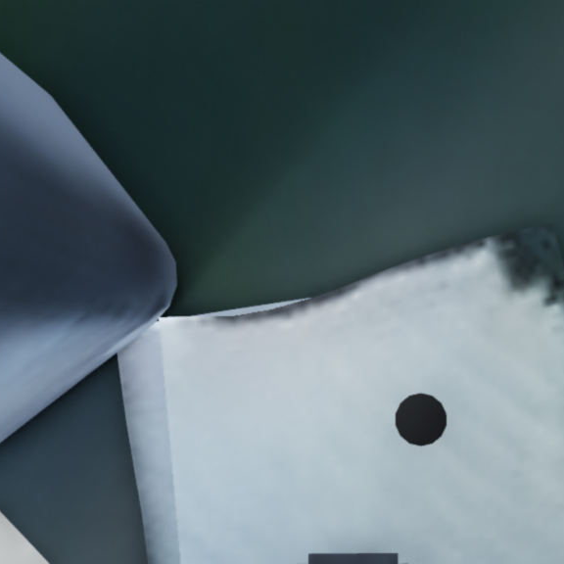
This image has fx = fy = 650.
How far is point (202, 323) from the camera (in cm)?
12.8
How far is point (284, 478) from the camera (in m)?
0.125
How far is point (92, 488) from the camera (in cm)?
12.9
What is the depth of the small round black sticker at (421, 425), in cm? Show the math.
Physical size ≈ 1.0 cm
Endpoints: (421, 392), (421, 446)
Size in pixels = 446 − 392 = 54 px
Depth = focal length × physical size ÷ size in pixels = 650 × 1.0 ÷ 54 = 12.0 cm
